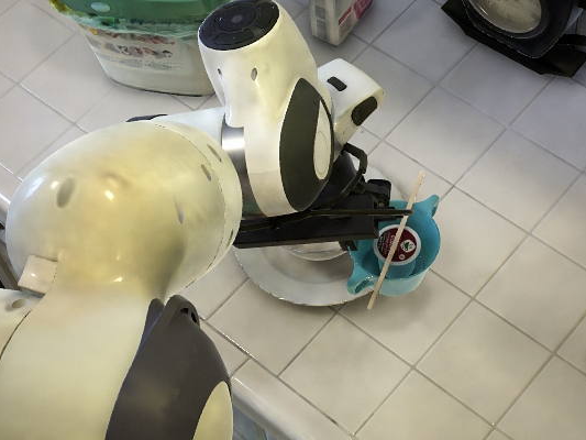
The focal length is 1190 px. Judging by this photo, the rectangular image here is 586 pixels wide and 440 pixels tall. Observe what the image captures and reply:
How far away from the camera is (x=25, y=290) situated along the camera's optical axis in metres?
1.87

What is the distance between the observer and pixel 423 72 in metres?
1.55

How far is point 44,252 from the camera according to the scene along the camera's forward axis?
0.63 m

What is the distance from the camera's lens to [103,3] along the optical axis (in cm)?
138.8

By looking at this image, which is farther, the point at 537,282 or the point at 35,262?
the point at 537,282

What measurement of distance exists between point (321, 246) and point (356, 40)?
0.33 meters

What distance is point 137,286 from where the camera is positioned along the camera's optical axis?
63.2 cm

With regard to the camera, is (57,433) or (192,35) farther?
(192,35)

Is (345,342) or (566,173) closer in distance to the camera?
(345,342)

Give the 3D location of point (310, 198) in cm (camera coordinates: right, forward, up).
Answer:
(1.4, 96.4, 1.7)

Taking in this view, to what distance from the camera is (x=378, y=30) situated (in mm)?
1592

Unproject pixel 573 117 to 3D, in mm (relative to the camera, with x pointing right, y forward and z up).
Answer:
(353, 1488, 129)

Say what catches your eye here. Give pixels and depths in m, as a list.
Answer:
- grey bowl (320, 256): 1.340 m
- stirrer (383, 275): 1.213 m

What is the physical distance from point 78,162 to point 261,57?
33.5cm

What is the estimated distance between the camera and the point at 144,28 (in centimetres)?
140.0

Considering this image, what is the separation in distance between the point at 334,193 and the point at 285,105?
0.14 m

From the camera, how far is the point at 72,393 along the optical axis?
1.895 ft

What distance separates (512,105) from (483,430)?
44.4 cm
